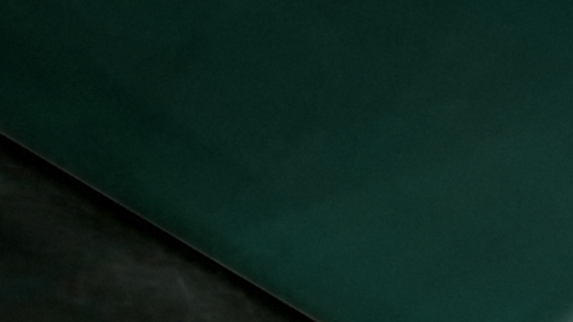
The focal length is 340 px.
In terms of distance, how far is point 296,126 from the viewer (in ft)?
0.17

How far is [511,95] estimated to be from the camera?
0.05m

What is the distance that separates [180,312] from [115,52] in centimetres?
3.9

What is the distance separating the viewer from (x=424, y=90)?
5.0 centimetres

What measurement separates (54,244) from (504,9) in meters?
0.07

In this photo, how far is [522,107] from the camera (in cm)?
5.0

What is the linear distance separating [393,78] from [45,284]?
52 millimetres

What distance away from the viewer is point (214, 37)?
0.168 feet

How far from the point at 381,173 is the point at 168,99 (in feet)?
0.12

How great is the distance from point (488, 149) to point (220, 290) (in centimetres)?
4.8

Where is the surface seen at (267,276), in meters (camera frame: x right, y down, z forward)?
(-0.003, 0.020, 0.058)

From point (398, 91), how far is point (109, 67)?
0.04m

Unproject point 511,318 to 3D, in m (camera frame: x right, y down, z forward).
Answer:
(0.039, 0.027, 0.056)

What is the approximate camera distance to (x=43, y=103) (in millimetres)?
55

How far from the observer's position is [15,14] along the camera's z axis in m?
0.05

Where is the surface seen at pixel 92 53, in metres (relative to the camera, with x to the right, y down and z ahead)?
(-0.029, -0.016, 0.053)

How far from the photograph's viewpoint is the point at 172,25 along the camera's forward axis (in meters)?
0.05

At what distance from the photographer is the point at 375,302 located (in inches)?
2.24
